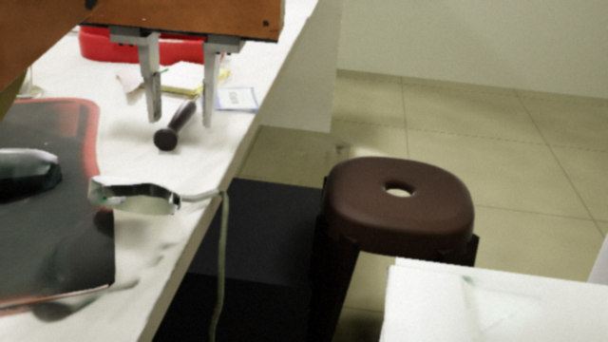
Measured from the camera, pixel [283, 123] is 2360 mm away.
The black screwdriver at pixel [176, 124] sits 456 mm from the camera.
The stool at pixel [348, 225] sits 979 mm from the camera.
